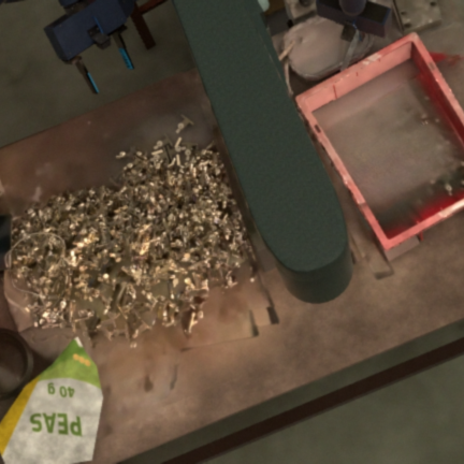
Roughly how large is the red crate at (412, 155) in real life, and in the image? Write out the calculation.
Physical size ≈ 40.3 cm
Edges: (352, 65), (445, 218)
Size in pixels = √((445 - 352)² + (218 - 65)²) = 179 px
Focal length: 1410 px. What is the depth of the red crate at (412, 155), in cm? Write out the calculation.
Distance from the camera = focal length × physical size / size in pixels = 1410 × 40.3 / 179 = 317.4 cm
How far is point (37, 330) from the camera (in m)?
3.219
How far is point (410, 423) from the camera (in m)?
3.882
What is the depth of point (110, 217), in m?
3.247
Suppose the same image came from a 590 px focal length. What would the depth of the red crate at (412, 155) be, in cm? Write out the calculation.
Distance from the camera = focal length × physical size / size in pixels = 590 × 40.3 / 179 = 132.8 cm
